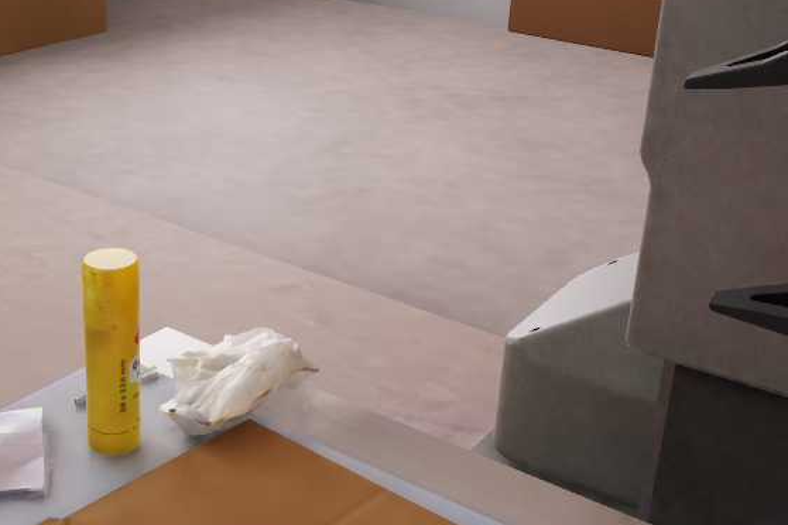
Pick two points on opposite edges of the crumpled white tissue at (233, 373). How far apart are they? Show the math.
Actual span ≈ 8.5 cm
Endpoints: (161, 410), (296, 342)
Apparent span = √((296 − 161)² + (410 − 342)²) = 151 px
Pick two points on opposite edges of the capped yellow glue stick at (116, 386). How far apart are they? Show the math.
Actual span ≈ 2.9 cm
Endpoints: (86, 388), (139, 386)
Apparent span = √((139 − 86)² + (388 − 386)²) = 53 px
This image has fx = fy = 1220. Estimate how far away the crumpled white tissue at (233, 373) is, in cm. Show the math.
Depth = focal length × actual span ÷ apparent span = 1220 × 8.5 ÷ 151 = 68.7 cm
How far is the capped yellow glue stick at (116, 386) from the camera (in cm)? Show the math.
Depth = focal length × actual span ÷ apparent span = 1220 × 2.9 ÷ 53 = 66.8 cm
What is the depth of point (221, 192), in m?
2.389
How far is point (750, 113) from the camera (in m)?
0.690
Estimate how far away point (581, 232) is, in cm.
224.2
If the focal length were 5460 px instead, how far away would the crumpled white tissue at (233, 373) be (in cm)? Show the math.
Depth = focal length × actual span ÷ apparent span = 5460 × 8.5 ÷ 151 = 307.4 cm
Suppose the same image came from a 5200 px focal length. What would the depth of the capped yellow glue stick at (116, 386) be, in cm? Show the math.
Depth = focal length × actual span ÷ apparent span = 5200 × 2.9 ÷ 53 = 284.5 cm
